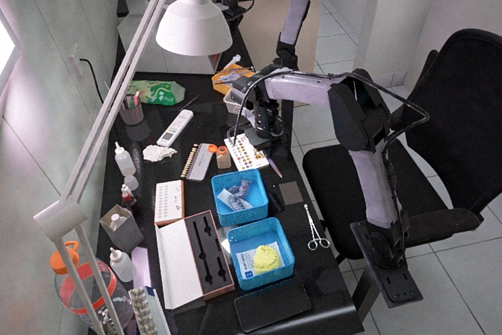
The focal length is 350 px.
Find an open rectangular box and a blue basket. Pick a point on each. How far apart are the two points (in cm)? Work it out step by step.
Open rectangular box: at (179, 243), depth ≈ 86.4 cm
Blue basket: at (271, 237), depth ≈ 89.0 cm
Difference across the image ≈ 23.1 cm
Depth difference = 89.0 - 86.4 = 2.6 cm
Total distance = sqrt(difference across the image^2 + depth difference^2) = sqrt(23.1^2 + 2.6^2) = 23.2 cm
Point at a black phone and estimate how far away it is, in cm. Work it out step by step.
Location: (284, 298)
Edge pixels: (238, 317), (305, 292)
Size in the image = sqrt((305 - 238)^2 + (317 - 292)^2) = 72 px
Physical size ≈ 16.0 cm
Distance from the camera = focal length * physical size / size in the image = 350 * 16.0 / 72 = 77.8 cm
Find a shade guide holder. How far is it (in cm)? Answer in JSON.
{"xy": [144, 305], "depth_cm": 72.6}
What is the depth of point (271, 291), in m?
0.79
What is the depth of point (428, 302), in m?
1.48
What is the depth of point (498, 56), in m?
1.04
